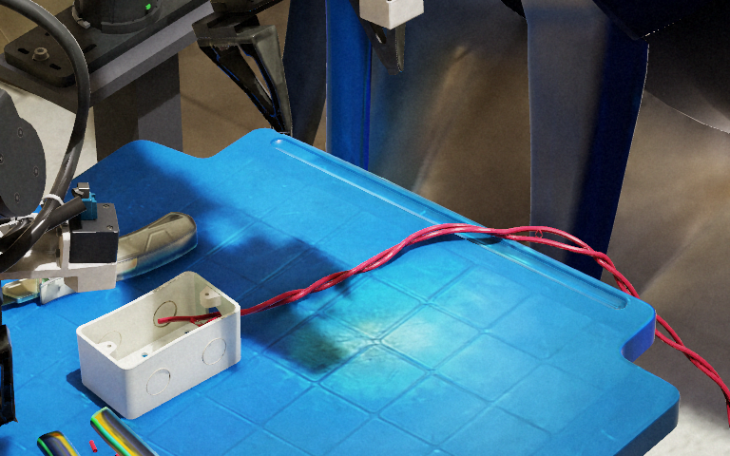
Q: How far back from the lens is the white plastic electrical box located at 186,365? Use a full sentence.
A: In this image, the depth of the white plastic electrical box located at 186,365 is roughly 1.92 m.
Q: Compare the utility knife located at 140,253 with pixel 713,47: which one is closer to the camera? Use a full sentence.
A: For the utility knife located at 140,253 versus pixel 713,47, closer to the camera is the utility knife located at 140,253.
Q: In terms of depth, which comes first from the camera: pixel 332,23 or the red twisted wires located at 496,233? Use a full sentence.
A: Of pixel 332,23 and the red twisted wires located at 496,233, the camera is closer to the red twisted wires located at 496,233.
Q: As seen in the photo, which lies farther from the camera: pixel 720,306 or pixel 376,358? Use a full sentence.
A: Of pixel 720,306 and pixel 376,358, the one farther from the camera is pixel 720,306.
Q: Which one is more in the foreground, pixel 427,87 or pixel 397,205? Use a full sentence.
A: Of pixel 427,87 and pixel 397,205, the lower depth value goes to pixel 397,205.
Q: What's the distance from my viewpoint to pixel 657,194? Use a full sentence.
A: In this image, the depth of pixel 657,194 is roughly 2.86 m.
